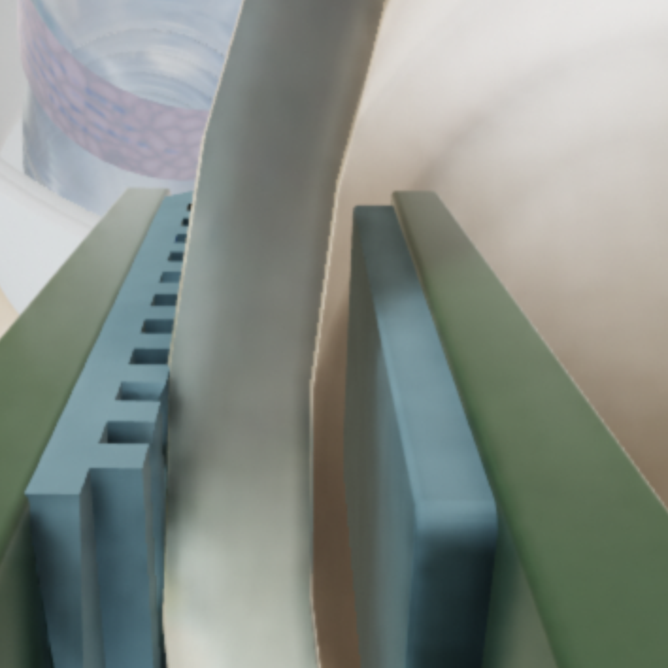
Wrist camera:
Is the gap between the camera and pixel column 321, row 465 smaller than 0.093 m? No
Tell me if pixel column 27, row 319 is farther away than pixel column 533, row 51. No
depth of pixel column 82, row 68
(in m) 0.249 m, roughly.
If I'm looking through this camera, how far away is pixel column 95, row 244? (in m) Roughly 0.065 m from the viewpoint.
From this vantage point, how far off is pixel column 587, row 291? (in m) Close to 0.134 m.
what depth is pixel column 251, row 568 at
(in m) Pixel column 251, row 568 sits about 0.046 m away.
